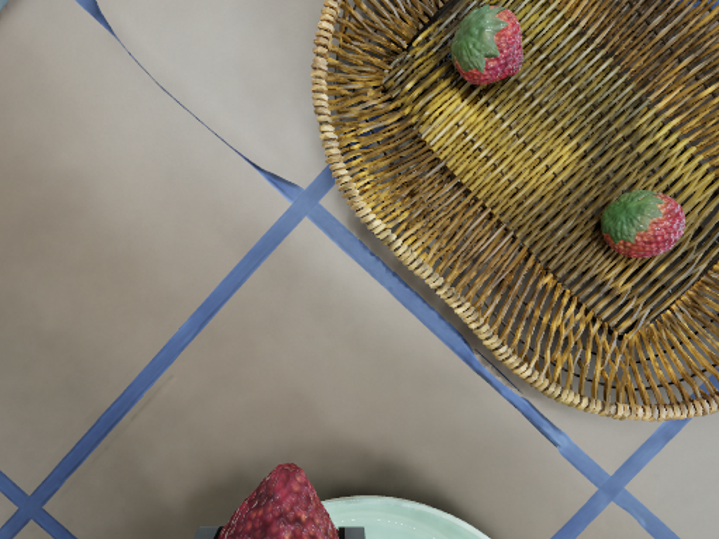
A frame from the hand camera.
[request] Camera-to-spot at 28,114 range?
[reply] 0.220 meters.
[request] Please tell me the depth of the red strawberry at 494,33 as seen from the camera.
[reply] 0.188 meters.
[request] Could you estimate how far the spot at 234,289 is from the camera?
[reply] 0.228 meters.
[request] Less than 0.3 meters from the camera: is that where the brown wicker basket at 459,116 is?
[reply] Yes.
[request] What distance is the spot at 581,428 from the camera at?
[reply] 0.239 meters.
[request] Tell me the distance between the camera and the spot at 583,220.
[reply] 0.225 meters.
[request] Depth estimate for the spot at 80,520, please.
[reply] 0.231 meters.
